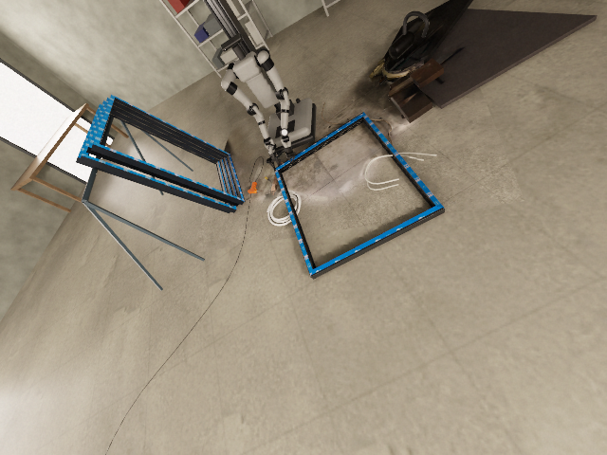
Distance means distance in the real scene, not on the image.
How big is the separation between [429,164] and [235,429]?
6.650 feet

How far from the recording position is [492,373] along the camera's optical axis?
1.068m

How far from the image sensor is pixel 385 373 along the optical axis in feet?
4.096

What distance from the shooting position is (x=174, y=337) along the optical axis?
2.030m

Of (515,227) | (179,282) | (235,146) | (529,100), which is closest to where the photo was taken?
(515,227)

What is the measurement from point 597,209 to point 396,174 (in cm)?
96.2

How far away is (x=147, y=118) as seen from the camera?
7.801ft

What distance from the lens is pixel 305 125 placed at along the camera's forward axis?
2207 mm

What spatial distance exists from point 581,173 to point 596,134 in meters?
0.256

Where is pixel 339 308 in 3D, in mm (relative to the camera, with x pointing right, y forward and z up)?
(213, 1508, -486)

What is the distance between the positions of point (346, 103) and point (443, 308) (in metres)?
1.954

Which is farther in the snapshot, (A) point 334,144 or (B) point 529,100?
(A) point 334,144

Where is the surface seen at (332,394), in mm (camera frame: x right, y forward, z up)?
(151, 1314, -875)

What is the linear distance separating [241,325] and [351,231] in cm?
101.8

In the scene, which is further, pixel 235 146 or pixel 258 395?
pixel 235 146

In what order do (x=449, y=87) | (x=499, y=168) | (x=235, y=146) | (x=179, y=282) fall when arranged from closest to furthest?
(x=499, y=168), (x=449, y=87), (x=179, y=282), (x=235, y=146)

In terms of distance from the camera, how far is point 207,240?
7.942ft

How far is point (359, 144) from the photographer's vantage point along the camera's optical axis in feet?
6.728

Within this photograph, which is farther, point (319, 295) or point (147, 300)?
point (147, 300)

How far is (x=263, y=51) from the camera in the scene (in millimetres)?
1753

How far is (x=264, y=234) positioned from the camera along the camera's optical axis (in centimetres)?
209.3

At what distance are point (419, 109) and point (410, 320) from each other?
145.9 cm

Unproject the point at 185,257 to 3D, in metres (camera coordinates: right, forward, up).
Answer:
(-1.155, 2.459, -0.292)
